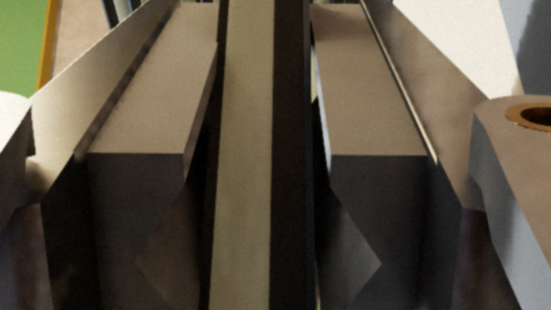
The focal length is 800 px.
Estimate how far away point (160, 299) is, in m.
0.067
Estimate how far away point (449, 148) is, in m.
0.061
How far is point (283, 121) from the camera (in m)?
0.088
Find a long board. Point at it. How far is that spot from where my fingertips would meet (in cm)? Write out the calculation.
Where the fingertips would meet: at (269, 69), depth ≈ 12.0 cm
Long board: at (266, 210), depth ≈ 8.1 cm
Forward = object depth - fingertip depth = 8.1 - 12.0 = -3.9 cm
Right of the fingertips ≈ 0.0 cm
Down from the fingertips ≈ 2.0 cm
Distance = √(forward² + right² + down²) = √((-3.9)² + 0.0² + 2.0²) = 4.4 cm
